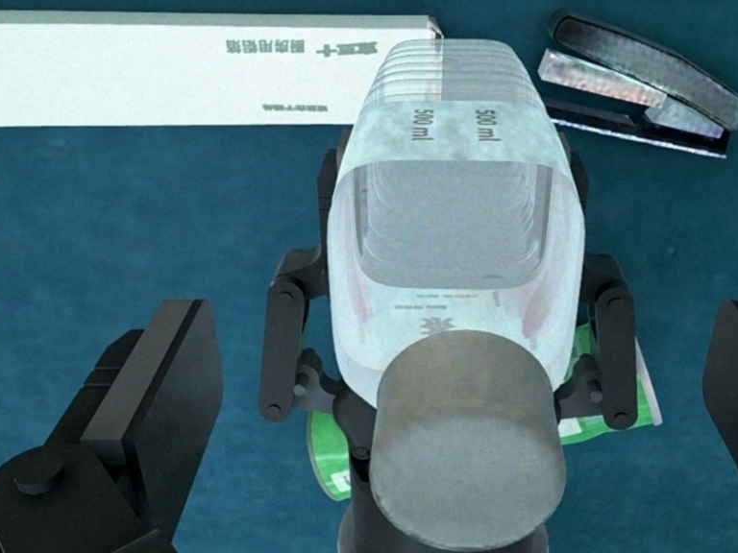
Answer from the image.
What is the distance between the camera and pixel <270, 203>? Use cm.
Roughly 43.7cm from the viewpoint.
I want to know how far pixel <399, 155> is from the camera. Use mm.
Estimated at 168mm.
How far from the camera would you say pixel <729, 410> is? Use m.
Pixel <729, 410> sits about 0.116m away.
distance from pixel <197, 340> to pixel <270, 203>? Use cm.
Around 32.4cm, point to point.
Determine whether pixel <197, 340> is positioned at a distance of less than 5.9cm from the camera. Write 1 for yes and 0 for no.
0
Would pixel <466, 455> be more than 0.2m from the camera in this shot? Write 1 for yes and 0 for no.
0
